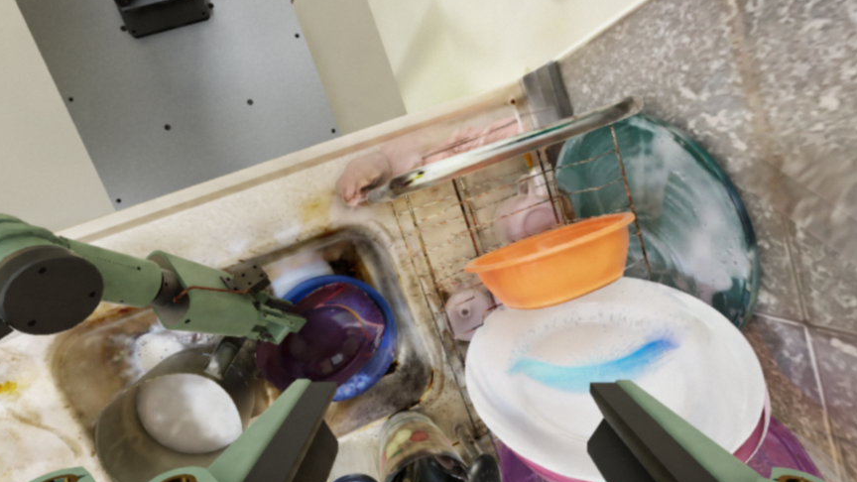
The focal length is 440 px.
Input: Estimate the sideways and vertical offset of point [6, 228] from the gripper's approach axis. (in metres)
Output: The sideways and vertical offset from the gripper's axis to point [6, 228] is 0.295 m to the left and 0.045 m up.
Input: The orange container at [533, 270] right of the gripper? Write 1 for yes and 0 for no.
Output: 1
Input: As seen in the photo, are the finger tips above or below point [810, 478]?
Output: In the photo, the finger tips are above point [810, 478].
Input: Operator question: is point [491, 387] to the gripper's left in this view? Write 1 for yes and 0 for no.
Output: 0
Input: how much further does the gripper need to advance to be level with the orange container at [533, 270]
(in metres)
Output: Something like 0.224 m.
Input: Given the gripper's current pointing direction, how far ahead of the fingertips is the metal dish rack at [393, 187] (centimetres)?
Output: 25.3 cm.
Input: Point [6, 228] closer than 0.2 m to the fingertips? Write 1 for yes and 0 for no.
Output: 0
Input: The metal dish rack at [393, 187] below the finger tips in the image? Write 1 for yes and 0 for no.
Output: 0.
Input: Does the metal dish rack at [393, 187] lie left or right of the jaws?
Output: My answer: left.
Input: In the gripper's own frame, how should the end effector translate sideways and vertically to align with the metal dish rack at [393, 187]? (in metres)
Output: It's 0.042 m to the left and 0.075 m up in the gripper's frame.
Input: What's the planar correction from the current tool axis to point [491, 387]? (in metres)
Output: The alignment correction needed for point [491, 387] in the gripper's frame is 0.046 m to the right and 0.106 m down.
